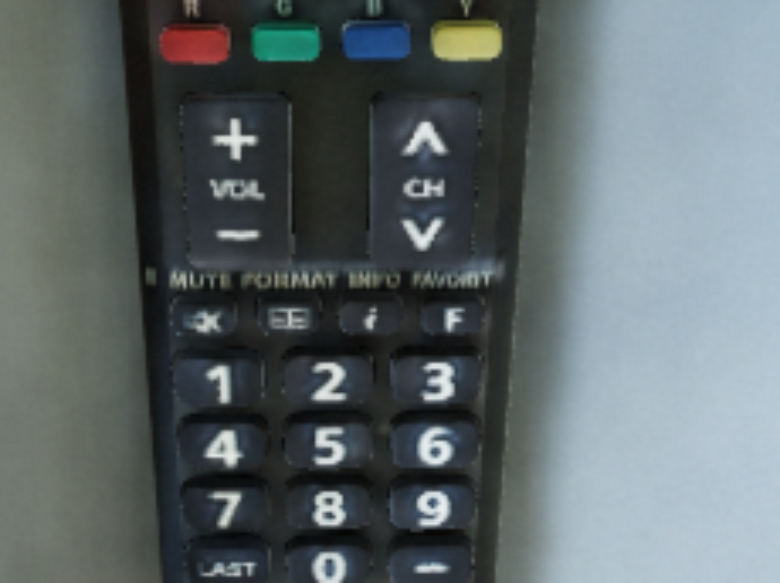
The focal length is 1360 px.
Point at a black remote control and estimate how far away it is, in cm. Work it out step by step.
Location: (337, 144)
Endpoints: (136, 225), (522, 225)
Size in the image = 522 - 136 = 386 px
True size ~ 4.9 cm
Depth = focal length * true size / size in the image = 1360 * 4.9 / 386 = 17.3 cm
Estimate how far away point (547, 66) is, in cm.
18.7
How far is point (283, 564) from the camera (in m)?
0.198
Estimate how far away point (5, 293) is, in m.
0.203
